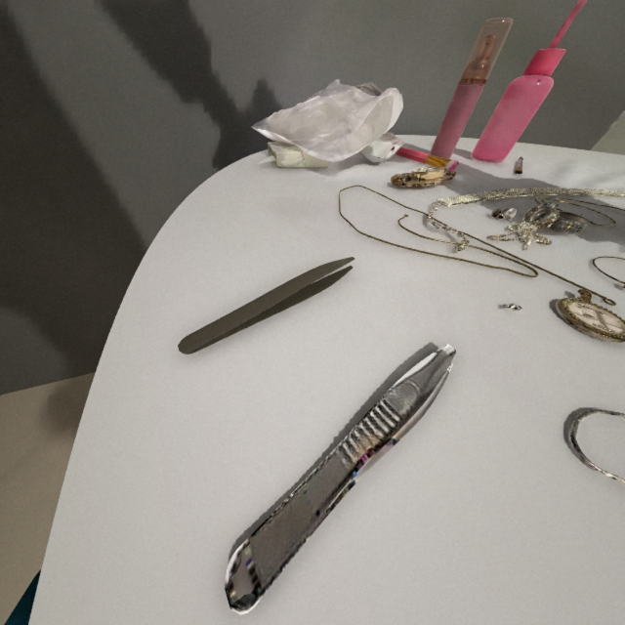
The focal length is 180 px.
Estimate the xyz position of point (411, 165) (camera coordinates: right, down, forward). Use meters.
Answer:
(0.149, -0.221, 0.278)

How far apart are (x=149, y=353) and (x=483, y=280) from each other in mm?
166

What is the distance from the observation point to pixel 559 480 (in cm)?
5.0

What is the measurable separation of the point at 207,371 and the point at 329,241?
0.10m

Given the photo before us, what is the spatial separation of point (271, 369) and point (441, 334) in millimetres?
73

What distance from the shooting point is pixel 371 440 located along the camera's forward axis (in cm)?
5.2

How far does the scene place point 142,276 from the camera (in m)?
0.10

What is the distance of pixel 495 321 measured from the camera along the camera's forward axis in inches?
3.39

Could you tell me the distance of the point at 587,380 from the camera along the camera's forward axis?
0.07 metres

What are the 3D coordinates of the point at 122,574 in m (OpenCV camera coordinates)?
(-0.039, 0.054, 0.038)

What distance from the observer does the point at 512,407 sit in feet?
0.20

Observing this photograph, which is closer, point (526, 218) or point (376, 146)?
point (526, 218)

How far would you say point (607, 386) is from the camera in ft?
0.22

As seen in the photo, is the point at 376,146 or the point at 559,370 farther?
the point at 376,146

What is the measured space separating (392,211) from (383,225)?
0.03 m

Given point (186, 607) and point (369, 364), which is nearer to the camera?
point (186, 607)

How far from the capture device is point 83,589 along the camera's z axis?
36 mm
